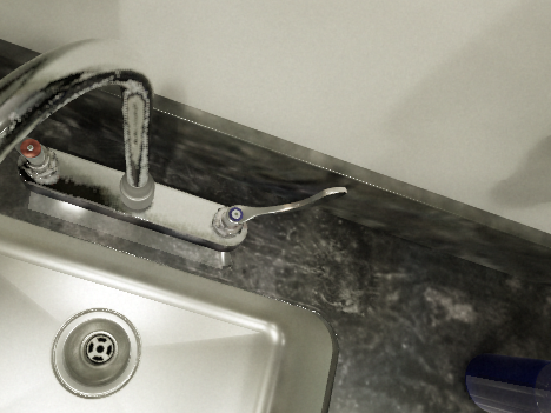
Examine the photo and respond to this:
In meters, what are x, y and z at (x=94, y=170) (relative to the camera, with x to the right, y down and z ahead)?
(-0.196, -0.037, 0.387)

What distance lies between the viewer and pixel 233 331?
0.56m

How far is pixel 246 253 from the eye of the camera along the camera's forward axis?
44.6 cm

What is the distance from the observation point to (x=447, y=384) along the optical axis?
48.9 centimetres

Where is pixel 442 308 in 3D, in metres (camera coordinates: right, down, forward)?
(0.188, 0.127, 0.514)

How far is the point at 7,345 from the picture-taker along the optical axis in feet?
1.47

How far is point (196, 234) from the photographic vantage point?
40.7cm

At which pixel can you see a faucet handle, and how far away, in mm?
(234, 212), 385 mm

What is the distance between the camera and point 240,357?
550mm

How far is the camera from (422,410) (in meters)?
0.47

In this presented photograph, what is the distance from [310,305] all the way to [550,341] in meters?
0.32

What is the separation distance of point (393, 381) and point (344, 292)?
0.11m

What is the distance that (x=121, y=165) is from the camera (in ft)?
1.39
